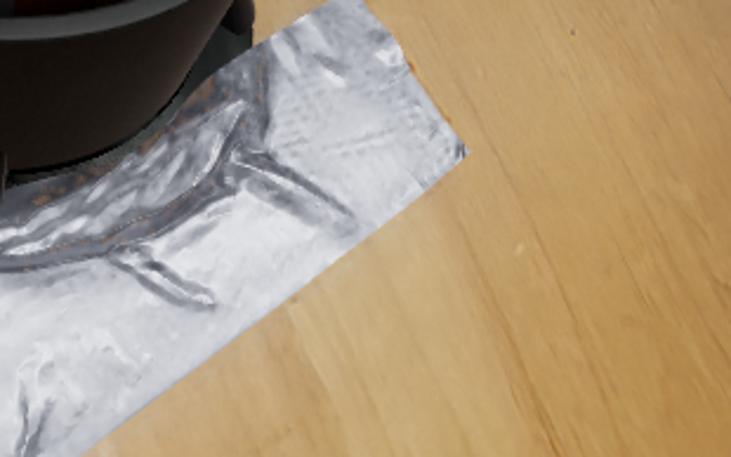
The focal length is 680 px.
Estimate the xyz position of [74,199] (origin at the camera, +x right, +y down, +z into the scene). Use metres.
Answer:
(-0.053, -0.005, 0.114)

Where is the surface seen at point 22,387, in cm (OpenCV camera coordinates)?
(-6.0, 2.8, 11.2)

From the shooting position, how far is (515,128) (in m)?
0.18

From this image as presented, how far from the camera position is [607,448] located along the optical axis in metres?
0.17

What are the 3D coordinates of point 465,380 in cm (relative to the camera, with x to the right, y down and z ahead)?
(2.0, 3.3, 15.6)

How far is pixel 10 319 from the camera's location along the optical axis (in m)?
0.11

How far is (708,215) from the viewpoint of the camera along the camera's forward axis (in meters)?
0.20

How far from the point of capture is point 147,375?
123mm

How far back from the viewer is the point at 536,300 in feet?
0.56

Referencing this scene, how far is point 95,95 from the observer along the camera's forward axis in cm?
8.3

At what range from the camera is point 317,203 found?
145mm

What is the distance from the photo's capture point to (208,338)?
13.0 cm

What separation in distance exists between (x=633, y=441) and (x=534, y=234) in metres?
0.05
